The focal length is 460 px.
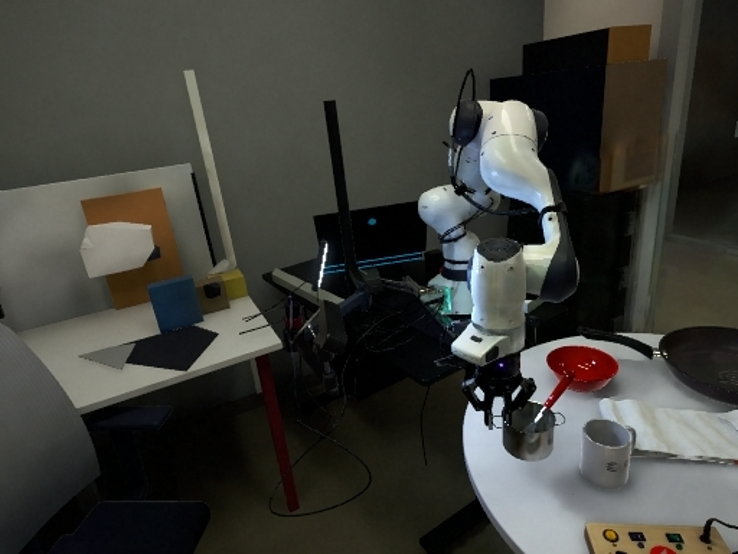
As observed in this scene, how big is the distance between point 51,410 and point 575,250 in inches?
84.05

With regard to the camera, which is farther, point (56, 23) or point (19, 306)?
point (19, 306)

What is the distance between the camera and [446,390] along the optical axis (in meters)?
2.408

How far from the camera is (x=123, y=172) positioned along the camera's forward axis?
6.093ft

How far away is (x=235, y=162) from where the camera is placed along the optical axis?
80.15 inches

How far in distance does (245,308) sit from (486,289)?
126.1 centimetres

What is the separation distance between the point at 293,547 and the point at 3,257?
150.7 cm

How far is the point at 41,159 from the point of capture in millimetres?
1728

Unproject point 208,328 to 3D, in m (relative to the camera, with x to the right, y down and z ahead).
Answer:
(-0.576, 0.184, 1.664)

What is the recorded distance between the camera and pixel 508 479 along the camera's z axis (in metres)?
0.901

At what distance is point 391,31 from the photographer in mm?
2180

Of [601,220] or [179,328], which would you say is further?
[601,220]

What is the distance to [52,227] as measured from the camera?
177.4 cm

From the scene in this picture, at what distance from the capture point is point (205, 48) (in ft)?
6.112

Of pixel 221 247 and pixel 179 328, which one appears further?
pixel 221 247

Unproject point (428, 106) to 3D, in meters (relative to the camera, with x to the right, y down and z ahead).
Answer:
(0.306, -0.875, 2.376)

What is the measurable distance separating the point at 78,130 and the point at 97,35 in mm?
351
